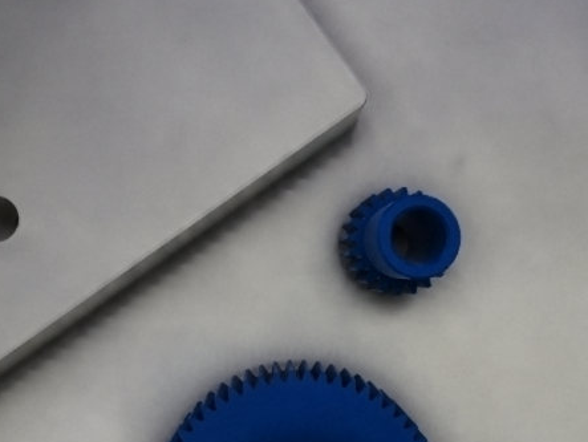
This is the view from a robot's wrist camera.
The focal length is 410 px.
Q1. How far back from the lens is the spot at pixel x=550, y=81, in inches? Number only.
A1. 4.0

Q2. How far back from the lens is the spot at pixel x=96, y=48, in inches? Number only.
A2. 3.3

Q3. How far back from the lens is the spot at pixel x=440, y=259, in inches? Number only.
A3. 2.9

